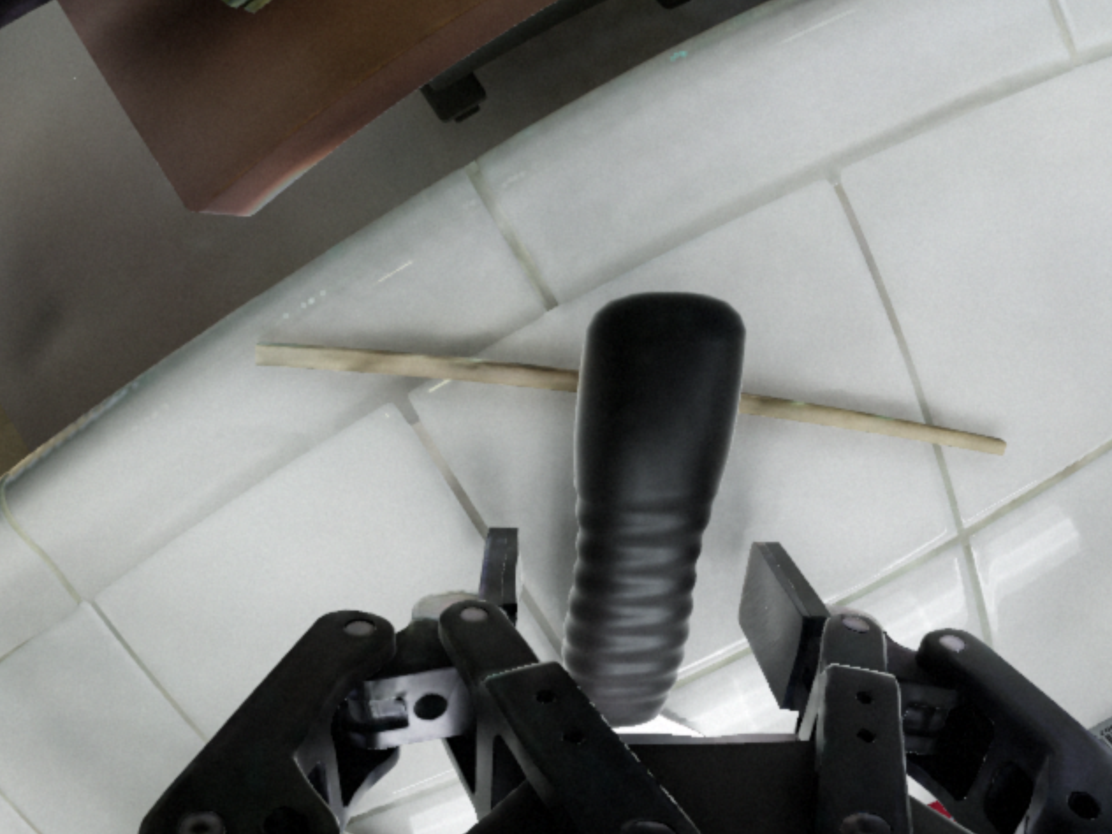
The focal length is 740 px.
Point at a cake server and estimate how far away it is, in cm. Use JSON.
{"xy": [634, 604], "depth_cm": 14.7}
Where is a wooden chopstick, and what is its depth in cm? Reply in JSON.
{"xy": [426, 366], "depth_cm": 15.6}
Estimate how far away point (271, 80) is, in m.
0.254
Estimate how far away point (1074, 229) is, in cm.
14.3
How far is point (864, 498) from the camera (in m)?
0.173
